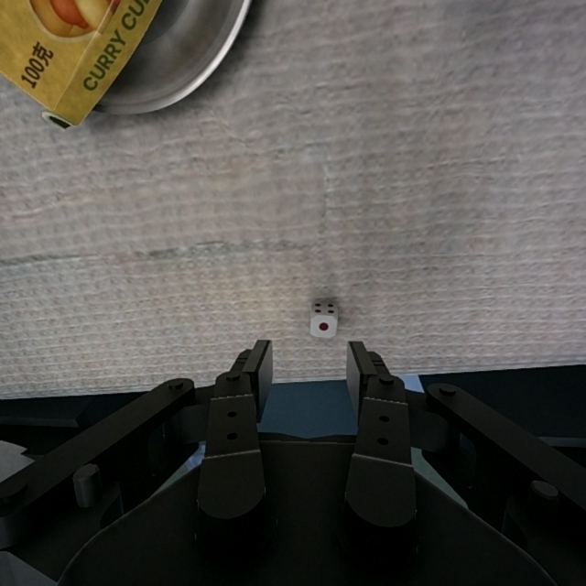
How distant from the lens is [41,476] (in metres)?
0.071

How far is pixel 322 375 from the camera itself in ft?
0.747

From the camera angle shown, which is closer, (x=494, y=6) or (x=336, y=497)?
(x=336, y=497)

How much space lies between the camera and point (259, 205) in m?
0.176

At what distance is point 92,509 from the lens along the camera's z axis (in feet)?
0.233

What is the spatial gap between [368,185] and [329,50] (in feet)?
0.202

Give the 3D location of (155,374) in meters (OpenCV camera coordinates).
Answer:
(-0.104, 0.062, 0.241)

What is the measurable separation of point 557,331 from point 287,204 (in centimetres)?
18.0

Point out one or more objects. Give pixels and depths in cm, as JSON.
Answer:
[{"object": "small white die", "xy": [320, 327], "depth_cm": 19.1}]

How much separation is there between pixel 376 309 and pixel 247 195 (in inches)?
4.01

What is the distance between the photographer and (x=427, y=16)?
13.5 cm

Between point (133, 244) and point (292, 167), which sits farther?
point (133, 244)

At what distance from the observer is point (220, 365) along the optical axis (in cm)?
23.2

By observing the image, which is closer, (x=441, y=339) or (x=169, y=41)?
(x=169, y=41)

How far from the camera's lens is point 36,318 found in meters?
0.226

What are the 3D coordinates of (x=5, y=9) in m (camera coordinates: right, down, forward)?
(-0.107, -0.105, 0.119)

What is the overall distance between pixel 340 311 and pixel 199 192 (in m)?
0.108

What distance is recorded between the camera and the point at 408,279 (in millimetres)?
188
